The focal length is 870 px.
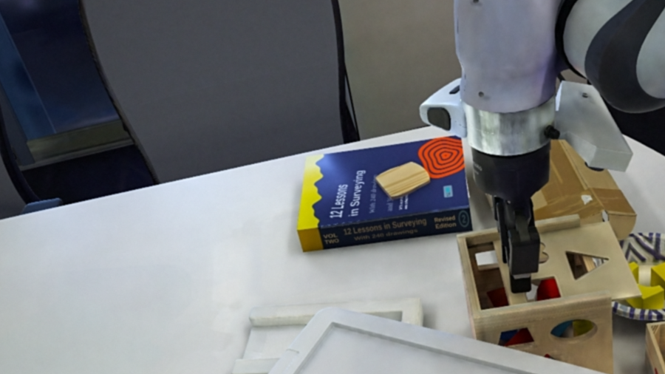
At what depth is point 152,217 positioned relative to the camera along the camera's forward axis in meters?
1.381

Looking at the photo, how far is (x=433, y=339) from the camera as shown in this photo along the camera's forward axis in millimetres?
872

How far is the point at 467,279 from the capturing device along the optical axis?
0.907 metres

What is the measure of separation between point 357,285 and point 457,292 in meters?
0.135

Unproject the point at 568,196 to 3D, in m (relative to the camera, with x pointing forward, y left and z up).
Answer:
(1.108, -0.306, -0.012)

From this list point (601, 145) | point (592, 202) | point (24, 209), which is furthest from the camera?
point (24, 209)

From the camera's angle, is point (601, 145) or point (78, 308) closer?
point (601, 145)

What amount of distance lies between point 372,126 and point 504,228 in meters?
2.034

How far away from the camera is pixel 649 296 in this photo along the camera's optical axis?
98.3cm

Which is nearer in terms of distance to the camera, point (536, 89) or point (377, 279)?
point (536, 89)

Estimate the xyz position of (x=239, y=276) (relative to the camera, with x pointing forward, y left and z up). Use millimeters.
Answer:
(1216, 129, -125)

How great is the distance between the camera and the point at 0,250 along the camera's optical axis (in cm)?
138.9

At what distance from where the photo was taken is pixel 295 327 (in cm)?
109.2

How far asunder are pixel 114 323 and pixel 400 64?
175.2 centimetres

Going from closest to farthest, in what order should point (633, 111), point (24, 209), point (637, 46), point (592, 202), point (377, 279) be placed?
point (637, 46) → point (633, 111) → point (592, 202) → point (377, 279) → point (24, 209)

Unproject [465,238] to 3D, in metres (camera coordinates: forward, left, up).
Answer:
(0.966, -0.150, -0.058)

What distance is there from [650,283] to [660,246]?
0.171ft

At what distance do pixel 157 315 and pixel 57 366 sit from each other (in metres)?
0.140

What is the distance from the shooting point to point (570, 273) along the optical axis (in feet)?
2.955

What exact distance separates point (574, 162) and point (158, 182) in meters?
0.879

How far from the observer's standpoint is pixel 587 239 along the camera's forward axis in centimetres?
93.9

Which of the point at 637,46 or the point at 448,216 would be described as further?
the point at 448,216

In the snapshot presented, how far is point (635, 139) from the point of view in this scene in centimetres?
260.2
